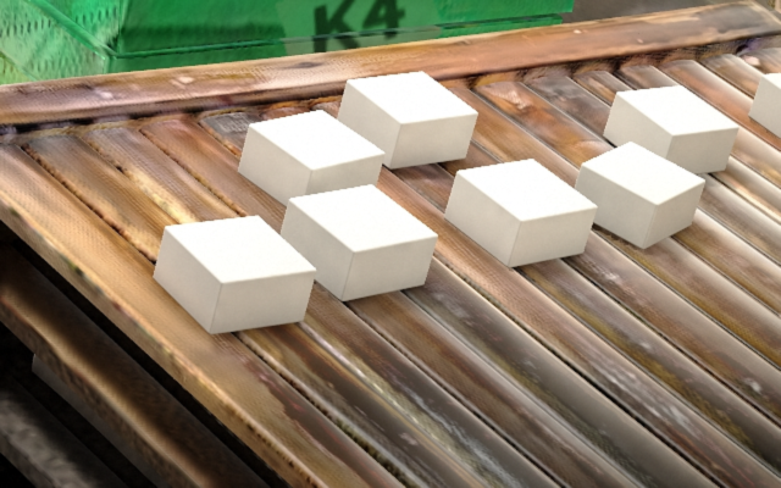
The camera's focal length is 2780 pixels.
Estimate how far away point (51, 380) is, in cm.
129.3
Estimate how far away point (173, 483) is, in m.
1.161
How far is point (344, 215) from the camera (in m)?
1.215
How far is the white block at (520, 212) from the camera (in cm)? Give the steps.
Physical span ≈ 6.8 cm
Endpoints: (461, 170), (577, 254)
Span in pixels = √((577 − 461)² + (254 − 170)²) = 143 px
Depth = focal length × physical span / span in pixels = 2780 × 6.8 / 143 = 132.2 cm
